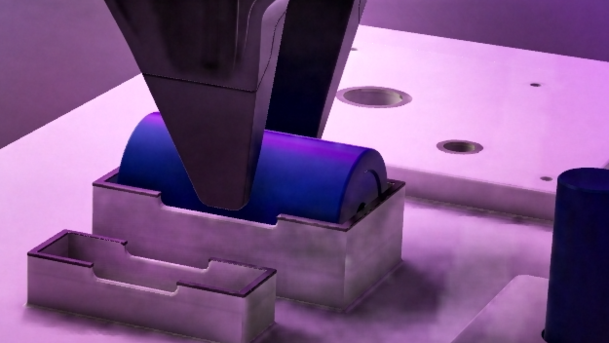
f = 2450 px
* **closest to lens, pixel 564,271 or pixel 86,53:** pixel 564,271
* **distance from camera to pixel 574,84:** 72.3 centimetres
* **pixel 220,52 depth (from camera):** 54.5 centimetres
* **depth reading for pixel 581,320:** 51.2 centimetres
* **depth at pixel 347,315:** 56.5 centimetres
* **pixel 77,171 / pixel 574,84 distance:** 15.9 centimetres
* **d(pixel 581,320, pixel 564,271):** 1.1 centimetres
